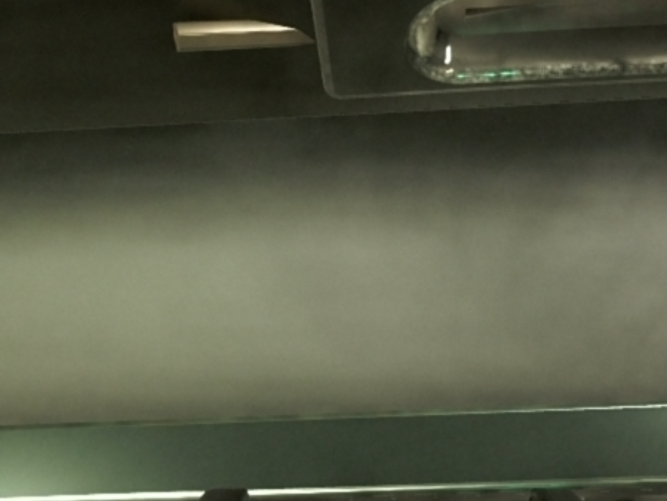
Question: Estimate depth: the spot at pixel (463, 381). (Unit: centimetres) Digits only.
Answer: 22.1

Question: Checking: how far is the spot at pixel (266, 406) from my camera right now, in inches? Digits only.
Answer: 8.8

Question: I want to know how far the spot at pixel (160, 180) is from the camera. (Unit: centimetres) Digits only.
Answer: 27.0

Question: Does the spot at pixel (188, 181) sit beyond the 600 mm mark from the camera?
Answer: No.

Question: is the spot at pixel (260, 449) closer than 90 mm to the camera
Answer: No.

